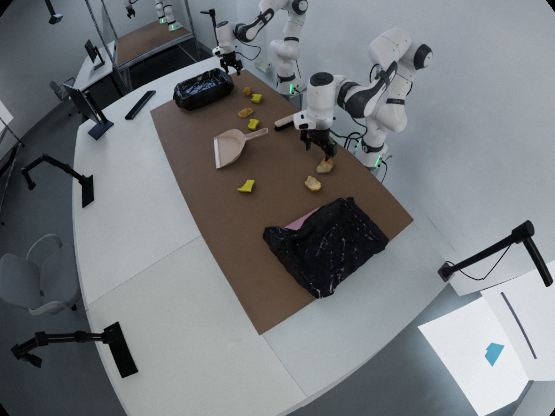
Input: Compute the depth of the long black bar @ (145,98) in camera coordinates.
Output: Somewhere near 149.1 cm.
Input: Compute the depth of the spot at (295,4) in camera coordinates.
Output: Somewhere near 96.6 cm.
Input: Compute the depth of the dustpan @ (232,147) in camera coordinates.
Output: Somewhere near 116.5 cm.
